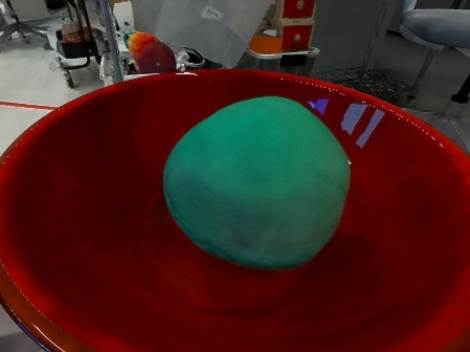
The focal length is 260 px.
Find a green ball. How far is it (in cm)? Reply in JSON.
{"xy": [276, 151], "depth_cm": 7.3}
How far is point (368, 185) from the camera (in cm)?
11.8
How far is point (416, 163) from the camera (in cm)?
10.1
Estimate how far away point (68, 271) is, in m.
0.075
